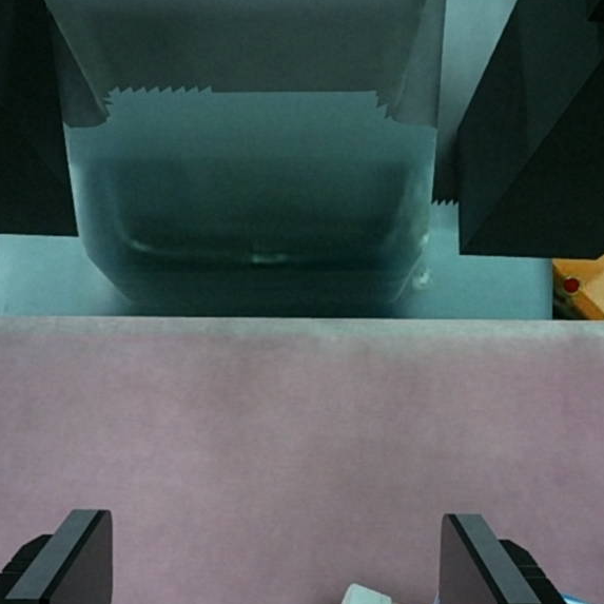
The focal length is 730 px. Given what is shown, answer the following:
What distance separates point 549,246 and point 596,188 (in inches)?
5.74

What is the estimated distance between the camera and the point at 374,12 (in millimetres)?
377

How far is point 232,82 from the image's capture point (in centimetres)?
44.2

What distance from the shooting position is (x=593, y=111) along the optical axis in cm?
45.4

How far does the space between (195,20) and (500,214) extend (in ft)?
1.14

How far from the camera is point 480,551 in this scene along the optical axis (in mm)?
127

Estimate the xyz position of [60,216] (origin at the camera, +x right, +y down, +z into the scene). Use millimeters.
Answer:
(-225, -80, 680)

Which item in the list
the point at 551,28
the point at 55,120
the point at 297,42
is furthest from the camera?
the point at 55,120

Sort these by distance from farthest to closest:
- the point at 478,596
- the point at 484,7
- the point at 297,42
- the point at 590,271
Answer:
the point at 590,271 > the point at 484,7 > the point at 297,42 > the point at 478,596

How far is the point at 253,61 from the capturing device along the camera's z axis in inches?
16.54

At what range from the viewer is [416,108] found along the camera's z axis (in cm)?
51.3

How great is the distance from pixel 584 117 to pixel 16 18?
1.252 ft

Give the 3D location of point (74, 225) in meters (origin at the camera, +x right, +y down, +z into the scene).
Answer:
(-0.219, -0.074, 0.702)

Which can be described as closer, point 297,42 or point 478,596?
point 478,596

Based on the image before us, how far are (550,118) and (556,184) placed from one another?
98 millimetres

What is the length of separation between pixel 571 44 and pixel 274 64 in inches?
7.20

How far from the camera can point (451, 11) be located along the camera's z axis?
2.689 ft

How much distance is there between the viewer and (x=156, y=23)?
0.38m

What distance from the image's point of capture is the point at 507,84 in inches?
23.14

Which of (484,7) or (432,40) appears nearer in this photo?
(432,40)

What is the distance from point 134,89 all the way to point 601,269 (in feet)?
2.49

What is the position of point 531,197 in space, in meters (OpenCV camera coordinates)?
(0.186, -0.085, 0.594)

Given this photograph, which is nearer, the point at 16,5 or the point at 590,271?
the point at 16,5
